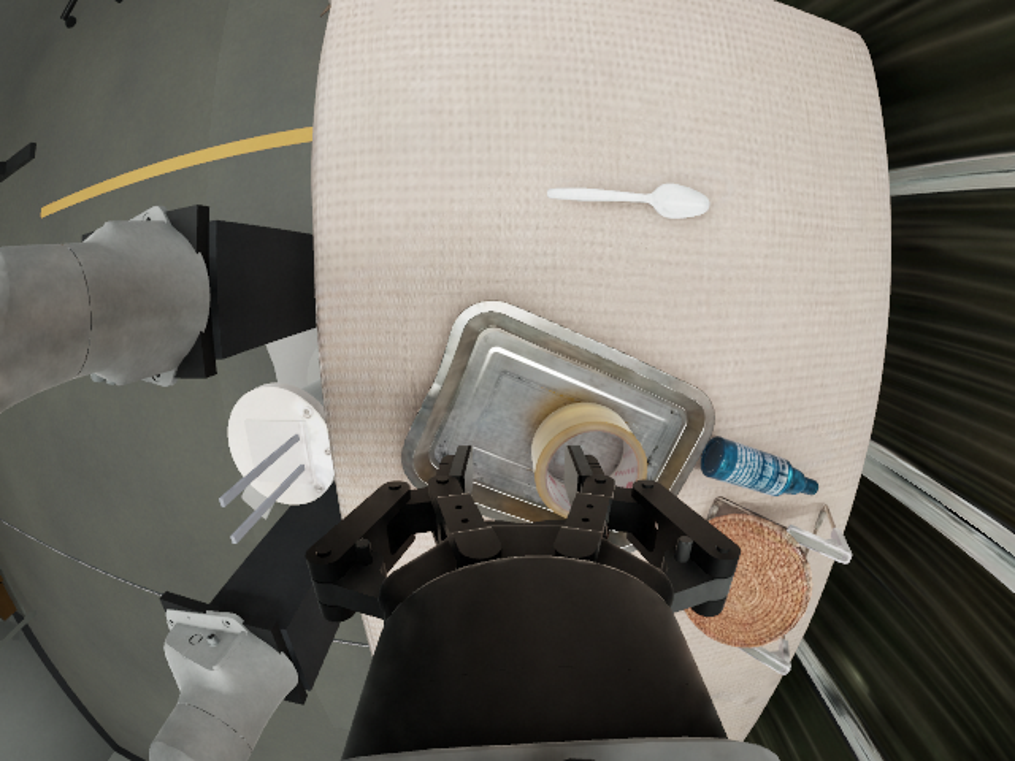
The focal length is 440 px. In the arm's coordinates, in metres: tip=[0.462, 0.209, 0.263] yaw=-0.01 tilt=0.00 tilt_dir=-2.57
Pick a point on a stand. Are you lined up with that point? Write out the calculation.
Stand: pixel (839, 554)
Spot straight below the gripper: (514, 381)
Offset right in the picture ≈ 0.299 m
Offset up in the picture ≈ -0.135 m
Picture right, in the arm's axes = (cos(yaw), sin(yaw)) = (cos(-0.01), sin(-0.01)) = (1.000, -0.010)
Picture up, in the arm's axes = (-sin(yaw), cos(yaw)) = (0.010, 1.000)
Move = offset right * picture right + offset up * picture up = 0.299 * (1.000, -0.010) + (-0.135) * (0.010, 1.000) = (0.298, -0.138) m
Target = tip + move = (0.462, 0.209) + (0.298, -0.138) = (0.760, 0.071) m
Length of the move = sqrt(0.298^2 + (-0.138)^2) = 0.328 m
Lined up (within 0.02 m)? 0.328 >= 0.02, so no
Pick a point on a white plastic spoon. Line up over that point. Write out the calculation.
White plastic spoon: pixel (666, 195)
Spot straight below the gripper: (514, 381)
Offset right in the picture ≈ 0.131 m
Offset up in the picture ≈ 0.164 m
Picture right, in the arm's axes = (cos(yaw), sin(yaw)) = (cos(-0.01), sin(-0.01)) = (1.000, -0.010)
Picture up, in the arm's axes = (-sin(yaw), cos(yaw)) = (0.010, 1.000)
Move = offset right * picture right + offset up * picture up = 0.131 * (1.000, -0.010) + 0.164 * (0.010, 1.000) = (0.133, 0.163) m
Target = tip + move = (0.462, 0.209) + (0.133, 0.163) = (0.595, 0.372) m
Length of the move = sqrt(0.133^2 + 0.163^2) = 0.210 m
Lined up before moving (within 0.02 m)? 0.210 >= 0.02, so no
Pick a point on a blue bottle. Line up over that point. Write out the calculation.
Blue bottle: pixel (763, 470)
Spot straight below the gripper: (514, 381)
Offset right in the picture ≈ 0.238 m
Offset up in the picture ≈ -0.079 m
Picture right, in the arm's axes = (cos(yaw), sin(yaw)) = (cos(-0.01), sin(-0.01)) = (1.000, -0.010)
Picture up, in the arm's axes = (-sin(yaw), cos(yaw)) = (0.010, 1.000)
Move = offset right * picture right + offset up * picture up = 0.238 * (1.000, -0.010) + (-0.079) * (0.010, 1.000) = (0.237, -0.081) m
Target = tip + move = (0.462, 0.209) + (0.237, -0.081) = (0.699, 0.128) m
Length of the move = sqrt(0.237^2 + (-0.081)^2) = 0.250 m
Lined up before moving (within 0.02 m)? 0.250 >= 0.02, so no
